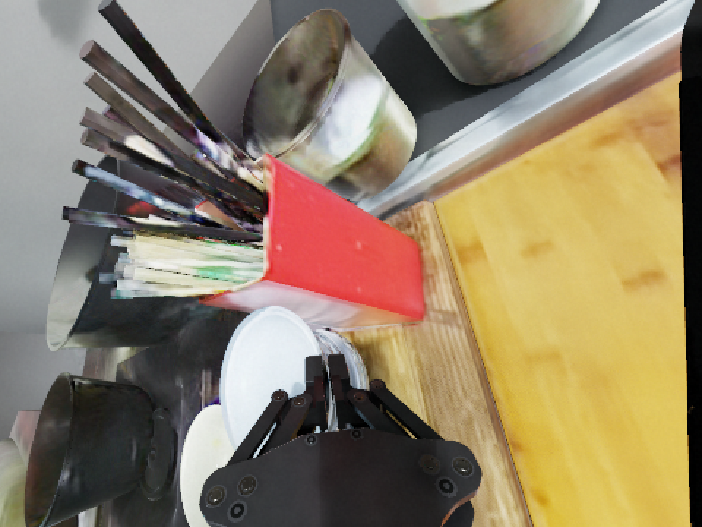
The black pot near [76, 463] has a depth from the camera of 37.5cm.
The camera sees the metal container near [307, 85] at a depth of 32.2cm.
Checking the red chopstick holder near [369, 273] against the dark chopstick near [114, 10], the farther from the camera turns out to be the red chopstick holder.
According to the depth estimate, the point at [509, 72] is 26.8cm from the camera.
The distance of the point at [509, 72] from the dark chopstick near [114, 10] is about 26.7cm.
